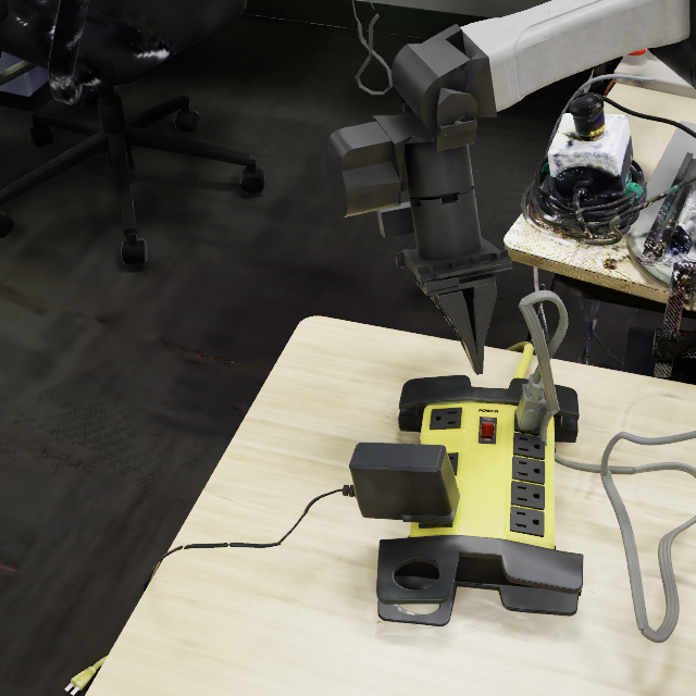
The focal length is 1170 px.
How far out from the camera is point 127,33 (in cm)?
238.2

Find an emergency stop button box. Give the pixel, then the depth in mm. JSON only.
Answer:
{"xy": [574, 162], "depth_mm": 1303}

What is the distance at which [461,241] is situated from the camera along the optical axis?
100.9 centimetres

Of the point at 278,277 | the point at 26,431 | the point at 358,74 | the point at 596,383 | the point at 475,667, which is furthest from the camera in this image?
the point at 358,74

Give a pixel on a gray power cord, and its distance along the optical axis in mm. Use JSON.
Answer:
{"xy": [637, 601], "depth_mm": 869}

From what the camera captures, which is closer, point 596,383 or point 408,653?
point 408,653

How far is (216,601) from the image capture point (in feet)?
3.108

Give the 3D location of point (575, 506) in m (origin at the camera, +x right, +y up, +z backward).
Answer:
(0.197, -0.137, -1.011)

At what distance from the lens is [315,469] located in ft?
3.461

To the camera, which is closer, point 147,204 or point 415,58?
point 415,58

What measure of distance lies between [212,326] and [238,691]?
5.542 feet

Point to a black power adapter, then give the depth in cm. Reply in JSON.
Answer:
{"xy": [386, 470], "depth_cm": 91.1}

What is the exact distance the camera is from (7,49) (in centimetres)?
246.6

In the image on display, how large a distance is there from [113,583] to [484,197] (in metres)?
1.364

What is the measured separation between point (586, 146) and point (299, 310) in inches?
52.18

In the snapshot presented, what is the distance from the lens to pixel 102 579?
2.031 metres

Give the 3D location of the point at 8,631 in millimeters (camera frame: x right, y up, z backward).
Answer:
(-568, -473, -1956)

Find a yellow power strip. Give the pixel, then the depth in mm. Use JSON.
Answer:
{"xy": [509, 506], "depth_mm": 955}

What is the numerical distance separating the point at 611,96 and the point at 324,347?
24.69 inches

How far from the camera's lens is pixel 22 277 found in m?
2.685

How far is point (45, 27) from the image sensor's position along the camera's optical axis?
241.3cm
